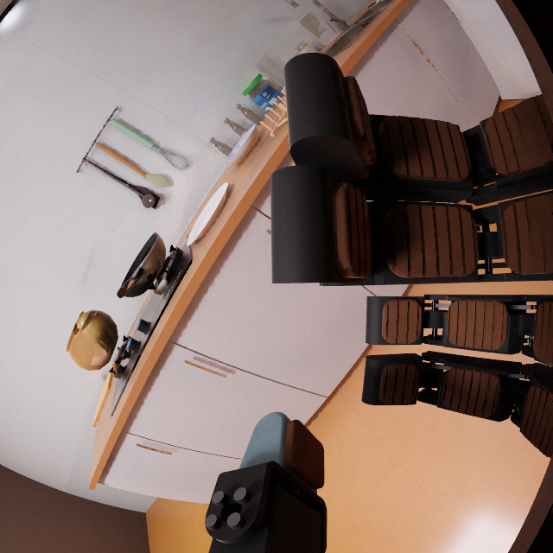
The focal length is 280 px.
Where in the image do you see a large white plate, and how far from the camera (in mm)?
(213, 203), 987 mm

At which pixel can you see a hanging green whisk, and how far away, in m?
(130, 133), 1.065 m

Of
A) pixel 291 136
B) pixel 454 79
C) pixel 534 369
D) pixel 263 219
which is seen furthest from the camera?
pixel 454 79

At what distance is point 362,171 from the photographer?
0.055 metres

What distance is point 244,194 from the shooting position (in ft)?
2.274

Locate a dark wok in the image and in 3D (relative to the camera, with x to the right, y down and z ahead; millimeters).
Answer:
(144, 261), at (-438, -50, 854)

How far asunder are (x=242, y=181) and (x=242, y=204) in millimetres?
142

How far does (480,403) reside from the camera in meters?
0.075

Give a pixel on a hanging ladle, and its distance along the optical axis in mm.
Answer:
(147, 200), 1215 mm

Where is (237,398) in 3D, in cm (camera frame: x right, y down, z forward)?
(-14.2, 44.2, 93.5)

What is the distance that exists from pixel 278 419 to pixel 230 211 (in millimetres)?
696

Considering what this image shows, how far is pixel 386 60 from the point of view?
2.319ft

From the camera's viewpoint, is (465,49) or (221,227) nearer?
(221,227)

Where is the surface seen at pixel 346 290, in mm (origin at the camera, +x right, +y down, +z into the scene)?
(240, 49, 940)

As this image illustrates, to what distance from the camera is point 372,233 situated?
65 millimetres

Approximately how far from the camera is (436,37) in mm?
725

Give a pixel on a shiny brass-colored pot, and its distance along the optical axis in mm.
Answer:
(99, 340), 891 mm

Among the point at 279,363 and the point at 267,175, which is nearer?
the point at 267,175

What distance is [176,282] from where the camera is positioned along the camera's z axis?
81.8 cm

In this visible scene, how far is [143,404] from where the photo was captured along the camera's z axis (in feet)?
2.666

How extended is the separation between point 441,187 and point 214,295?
2.486 ft

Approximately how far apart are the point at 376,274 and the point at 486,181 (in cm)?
4.6
